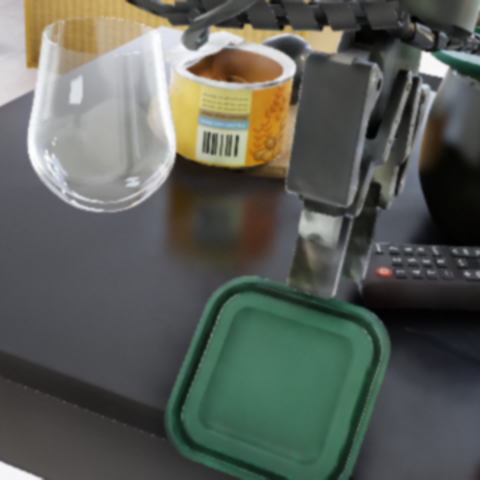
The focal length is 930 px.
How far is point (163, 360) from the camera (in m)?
0.467
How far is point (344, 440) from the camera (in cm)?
41.1
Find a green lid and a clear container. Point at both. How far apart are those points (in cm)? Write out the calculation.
Green lid: at (259, 408), depth ≈ 42.2 cm
Clear container: at (100, 126), depth ≈ 53.8 cm
Offset across the image ≈ 17.1 cm
Depth offset = 53.8 - 42.2 = 11.6 cm
Distance = √(offset across the image² + depth offset²) = √(17.1² + 11.6²) = 20.7 cm
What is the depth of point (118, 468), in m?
0.487
